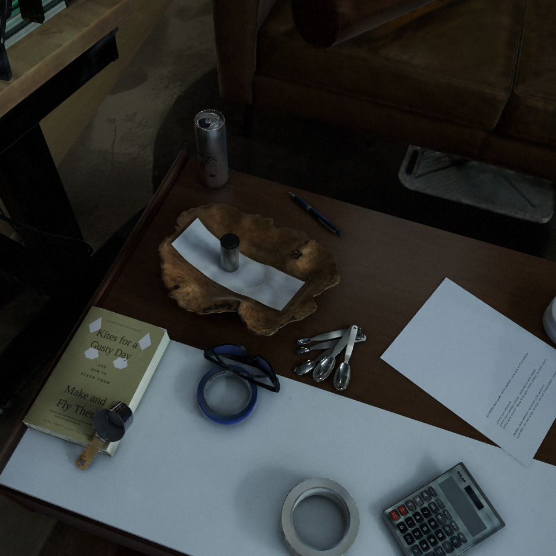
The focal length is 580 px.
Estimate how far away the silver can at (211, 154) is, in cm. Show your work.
True size ~ 15.7 cm
Opposite edges: (209, 109), (213, 187)
Size in pixels = sqrt((213 - 209)**2 + (187 - 109)**2) = 78 px
Distance = focal length * true size / size in pixels = 580 * 15.7 / 78 = 116.7 cm
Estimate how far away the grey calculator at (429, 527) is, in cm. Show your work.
True size ~ 14.4 cm
Opposite edges: (400, 546), (484, 493)
Size in pixels = sqrt((484 - 400)**2 + (546 - 493)**2) = 99 px
Distance = focal length * true size / size in pixels = 580 * 14.4 / 99 = 84.4 cm
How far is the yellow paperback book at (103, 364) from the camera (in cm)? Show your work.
True size ~ 21.2 cm
Opposite edges: (66, 441), (127, 316)
Size in pixels = sqrt((127 - 66)**2 + (441 - 316)**2) = 139 px
Distance = focal length * true size / size in pixels = 580 * 21.2 / 139 = 88.5 cm
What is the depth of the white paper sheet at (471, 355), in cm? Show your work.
True size ~ 27.8 cm
Opposite edges: (415, 314), (555, 417)
Size in pixels = sqrt((555 - 415)**2 + (417 - 314)**2) = 174 px
Distance = focal length * true size / size in pixels = 580 * 27.8 / 174 = 92.7 cm
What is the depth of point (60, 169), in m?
1.718
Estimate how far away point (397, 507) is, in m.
0.837
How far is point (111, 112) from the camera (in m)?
1.860
